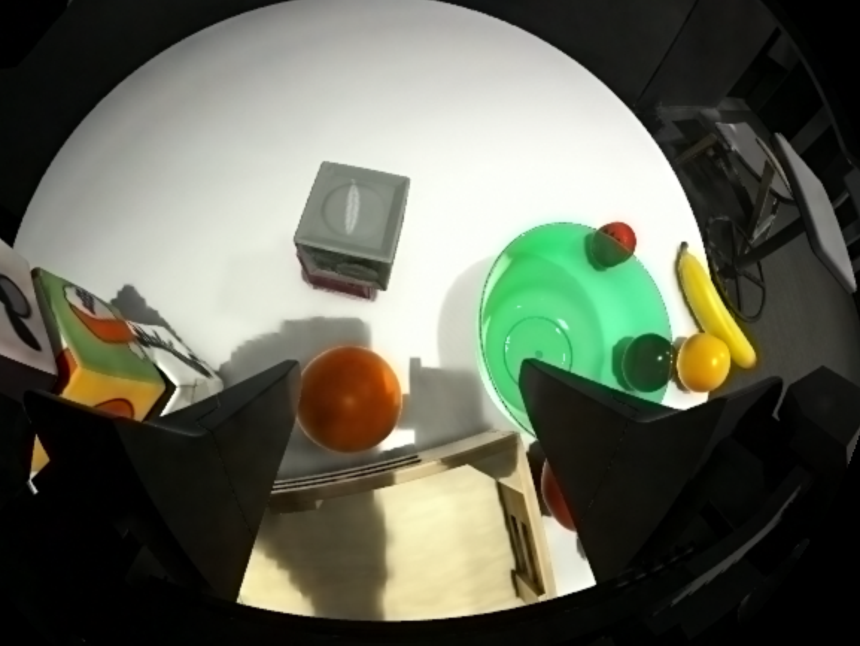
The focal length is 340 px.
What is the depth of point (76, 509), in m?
0.028
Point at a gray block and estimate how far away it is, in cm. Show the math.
Pixel: (358, 248)
Opposite edges: (302, 213), (400, 235)
Span in pixels = √((400 − 302)² + (235 − 213)²) = 100 px
True span ≈ 5.5 cm
Distance = focal length × true span ÷ span in pixels = 340 × 5.5 ÷ 100 = 18.7 cm
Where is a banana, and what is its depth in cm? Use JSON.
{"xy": [710, 308], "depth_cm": 24.8}
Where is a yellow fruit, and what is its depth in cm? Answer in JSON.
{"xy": [695, 361], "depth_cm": 22.1}
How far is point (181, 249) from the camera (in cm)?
29.2
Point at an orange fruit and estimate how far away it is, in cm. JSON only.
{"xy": [343, 419], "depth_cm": 17.9}
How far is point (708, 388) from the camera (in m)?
0.212
